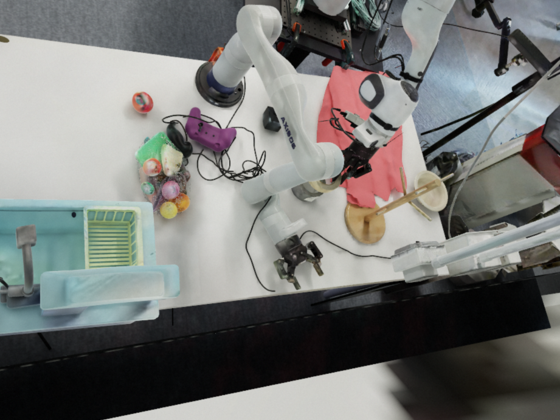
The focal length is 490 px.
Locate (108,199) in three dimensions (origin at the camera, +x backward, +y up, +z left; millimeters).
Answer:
(-1285, 29, 449)

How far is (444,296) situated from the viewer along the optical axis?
2.72 meters

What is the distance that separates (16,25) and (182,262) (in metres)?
1.48

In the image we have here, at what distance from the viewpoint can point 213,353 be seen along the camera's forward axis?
2026 mm

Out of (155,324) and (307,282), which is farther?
(155,324)

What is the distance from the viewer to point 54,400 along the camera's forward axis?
1.72 metres

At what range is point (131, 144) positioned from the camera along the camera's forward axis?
4.476 feet

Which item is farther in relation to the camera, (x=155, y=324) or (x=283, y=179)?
(x=155, y=324)

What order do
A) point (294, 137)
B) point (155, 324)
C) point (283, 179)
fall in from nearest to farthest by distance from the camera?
point (294, 137) < point (283, 179) < point (155, 324)

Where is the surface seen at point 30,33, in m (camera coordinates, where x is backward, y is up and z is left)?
(-2.107, 0.759, 1.073)

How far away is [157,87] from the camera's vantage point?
146.0 centimetres

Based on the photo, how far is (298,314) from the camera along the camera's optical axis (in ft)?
7.44

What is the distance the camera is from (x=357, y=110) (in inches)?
70.40

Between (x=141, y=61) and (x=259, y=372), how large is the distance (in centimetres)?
133.6

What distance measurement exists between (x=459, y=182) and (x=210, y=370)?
149.0cm

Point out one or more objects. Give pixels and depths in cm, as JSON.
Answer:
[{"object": "wooden mug tree", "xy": [365, 222], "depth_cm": 164.4}, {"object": "light-blue toy", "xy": [141, 263], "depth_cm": 116.3}, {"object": "blue toy sink", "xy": [36, 279], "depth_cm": 113.7}, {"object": "purple game controller", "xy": [219, 141], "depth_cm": 144.0}]

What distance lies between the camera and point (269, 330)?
2173mm

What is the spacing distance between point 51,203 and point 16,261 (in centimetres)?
16.2
